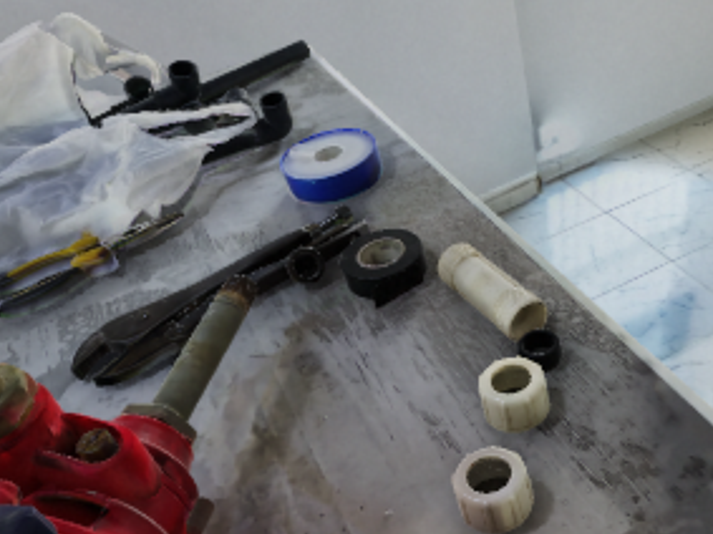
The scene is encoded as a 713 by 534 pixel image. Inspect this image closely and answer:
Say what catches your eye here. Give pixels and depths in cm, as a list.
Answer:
- cream plastic nut (484,517): 37.8 cm
- cream threaded coupling (490,301): 49.5 cm
- white coupling nut (535,396): 42.2 cm
- black tape roll (411,265): 55.8 cm

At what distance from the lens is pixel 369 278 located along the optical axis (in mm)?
559

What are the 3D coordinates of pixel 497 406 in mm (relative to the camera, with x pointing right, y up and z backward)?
(77, -77, -425)

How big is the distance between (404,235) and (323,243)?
6.5 centimetres

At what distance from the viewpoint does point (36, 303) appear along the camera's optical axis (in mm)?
667

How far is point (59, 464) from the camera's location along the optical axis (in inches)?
13.67

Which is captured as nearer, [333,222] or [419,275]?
[419,275]

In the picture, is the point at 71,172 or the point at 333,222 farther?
the point at 71,172

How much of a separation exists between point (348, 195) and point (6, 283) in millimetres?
279

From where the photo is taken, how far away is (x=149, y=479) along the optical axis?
361 millimetres

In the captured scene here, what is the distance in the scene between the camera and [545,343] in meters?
0.479

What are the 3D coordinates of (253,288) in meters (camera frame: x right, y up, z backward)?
(-0.060, -0.014, -0.502)

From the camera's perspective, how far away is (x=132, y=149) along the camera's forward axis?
0.736 m

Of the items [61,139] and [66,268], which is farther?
[61,139]

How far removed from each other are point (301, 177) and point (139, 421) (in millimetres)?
329

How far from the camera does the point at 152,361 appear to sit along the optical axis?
56.8 centimetres

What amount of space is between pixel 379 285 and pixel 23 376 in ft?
0.820

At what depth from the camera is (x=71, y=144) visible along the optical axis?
2.477ft
